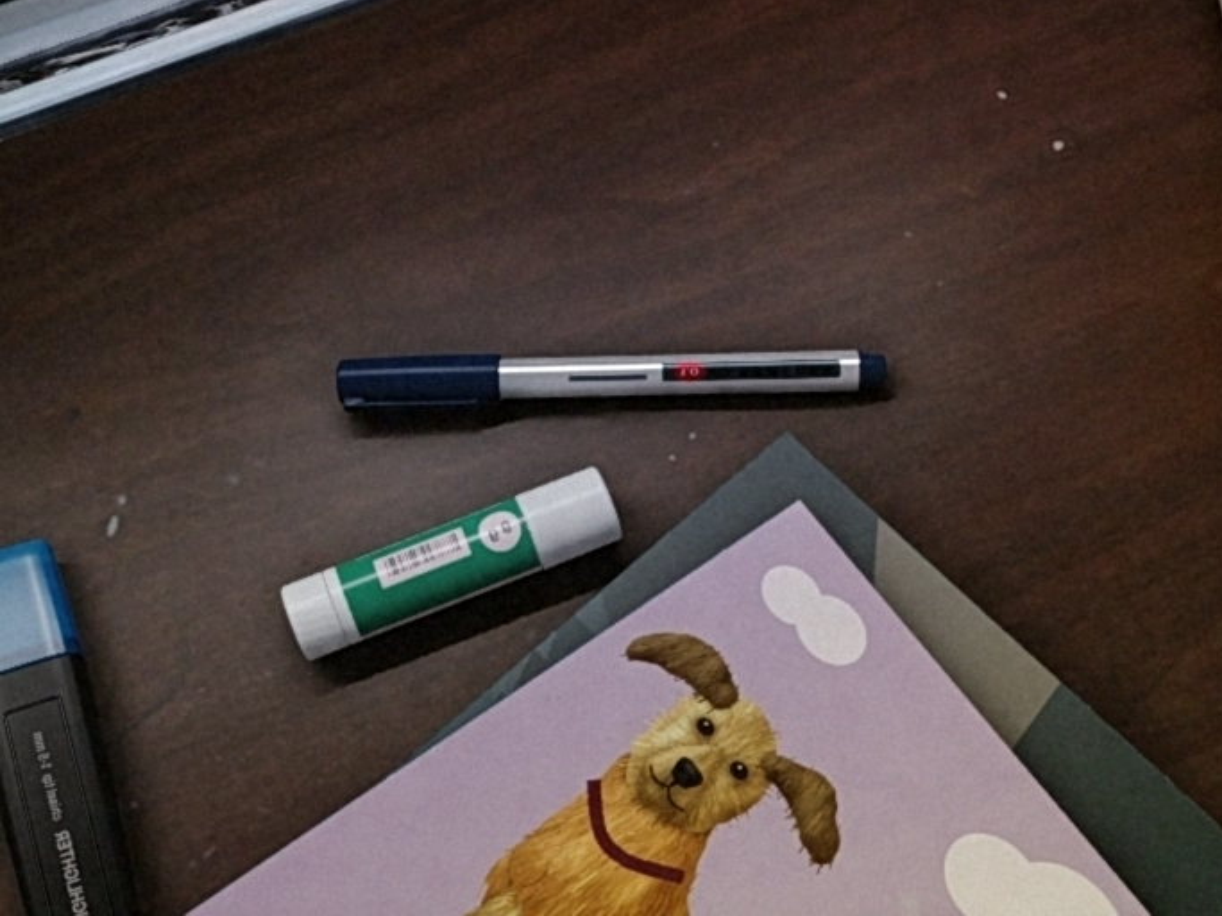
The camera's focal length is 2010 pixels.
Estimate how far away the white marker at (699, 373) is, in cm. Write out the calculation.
Physical span: about 10.0 cm
Edge pixels: (499, 378), (887, 370)
Apparent span = sqrt((887 - 499)^2 + (378 - 370)^2) = 388 px
Distance from the camera = focal length * physical span / apparent span = 2010 * 10.0 / 388 = 51.8 cm
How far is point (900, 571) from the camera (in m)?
0.47
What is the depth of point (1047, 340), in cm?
53.1
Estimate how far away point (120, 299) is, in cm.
54.2
